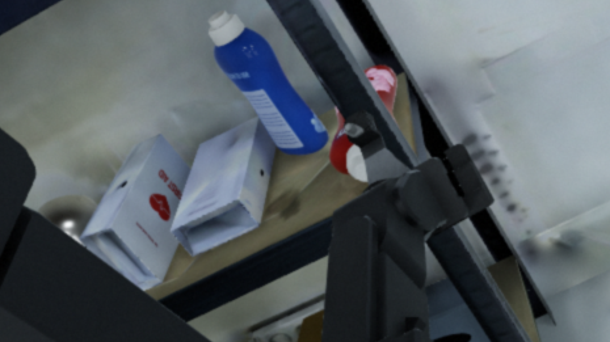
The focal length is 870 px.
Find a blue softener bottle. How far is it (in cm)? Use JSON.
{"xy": [266, 97], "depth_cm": 119.6}
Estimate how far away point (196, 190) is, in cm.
120.7
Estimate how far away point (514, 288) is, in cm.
143.4
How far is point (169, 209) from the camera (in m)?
1.236
